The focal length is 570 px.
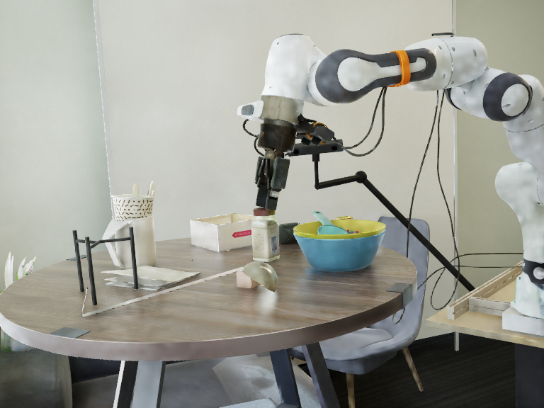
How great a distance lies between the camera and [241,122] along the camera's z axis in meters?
2.62

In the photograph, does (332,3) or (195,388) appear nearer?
(195,388)

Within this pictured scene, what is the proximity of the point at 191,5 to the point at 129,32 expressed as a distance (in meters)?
0.30

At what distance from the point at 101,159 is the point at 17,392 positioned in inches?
43.65

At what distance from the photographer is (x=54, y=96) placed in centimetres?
237.7

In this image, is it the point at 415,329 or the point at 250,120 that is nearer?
the point at 415,329

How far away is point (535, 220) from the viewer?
1.43 m

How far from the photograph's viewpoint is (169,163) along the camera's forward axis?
2522 millimetres

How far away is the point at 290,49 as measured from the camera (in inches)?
43.71

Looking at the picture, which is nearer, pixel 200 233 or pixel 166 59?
pixel 200 233

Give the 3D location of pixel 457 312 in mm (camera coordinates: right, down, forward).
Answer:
(524, 305, 1609)

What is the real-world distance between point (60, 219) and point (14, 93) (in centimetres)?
54.7

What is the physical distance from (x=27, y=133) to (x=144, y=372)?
5.589ft

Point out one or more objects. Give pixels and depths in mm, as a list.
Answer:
- glass spice jar (264, 251): 1153 mm
- blue bowl (355, 257): 1029 mm
- yellow bowl (379, 227): 1107 mm
- light wooden box (222, 227): 1276 mm
- white patterned container (129, 211): 1132 mm
- white napkin (151, 278): 994 mm

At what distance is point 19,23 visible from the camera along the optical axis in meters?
2.29

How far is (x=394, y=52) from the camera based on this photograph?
110.4cm

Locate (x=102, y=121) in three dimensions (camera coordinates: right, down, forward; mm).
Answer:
(-737, -359, 2479)

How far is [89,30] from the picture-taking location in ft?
7.93
